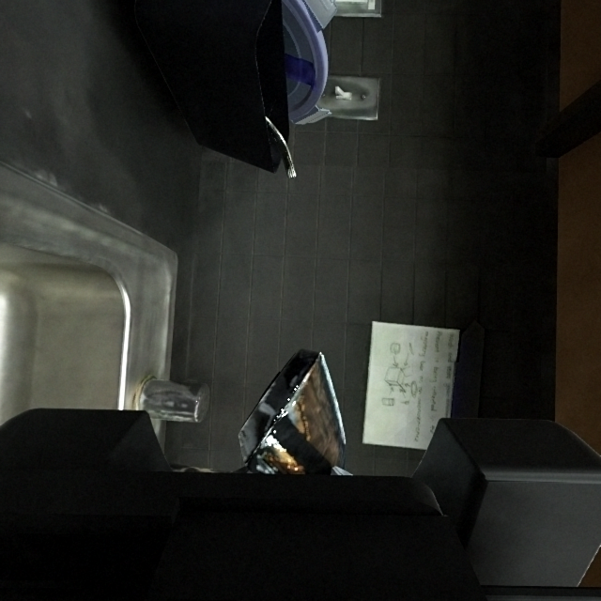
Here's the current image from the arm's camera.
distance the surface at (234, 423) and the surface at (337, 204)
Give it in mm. 365
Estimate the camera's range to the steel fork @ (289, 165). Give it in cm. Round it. 29
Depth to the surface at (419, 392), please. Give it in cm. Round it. 44
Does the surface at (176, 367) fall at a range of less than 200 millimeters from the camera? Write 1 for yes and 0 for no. 0
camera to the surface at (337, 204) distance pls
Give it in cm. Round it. 46
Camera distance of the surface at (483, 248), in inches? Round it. 18
